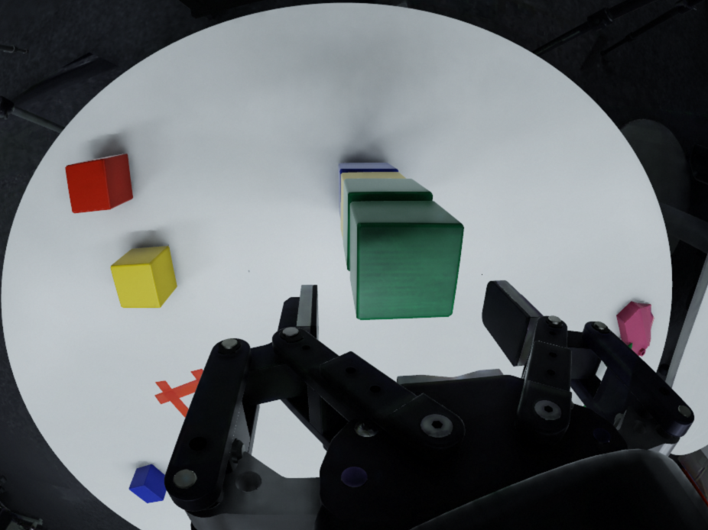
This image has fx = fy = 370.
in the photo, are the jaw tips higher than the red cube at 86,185 No
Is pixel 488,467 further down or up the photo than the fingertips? Down
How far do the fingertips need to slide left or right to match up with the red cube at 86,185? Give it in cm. left: 26
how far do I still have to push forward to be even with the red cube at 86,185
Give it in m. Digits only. 0.15
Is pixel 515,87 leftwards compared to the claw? No
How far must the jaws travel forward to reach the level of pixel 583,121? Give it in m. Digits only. 0.20
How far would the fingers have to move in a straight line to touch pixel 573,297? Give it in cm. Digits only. 37
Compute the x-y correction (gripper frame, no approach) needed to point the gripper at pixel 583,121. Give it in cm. right: 25, up: 11
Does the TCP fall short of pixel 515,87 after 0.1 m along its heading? Yes
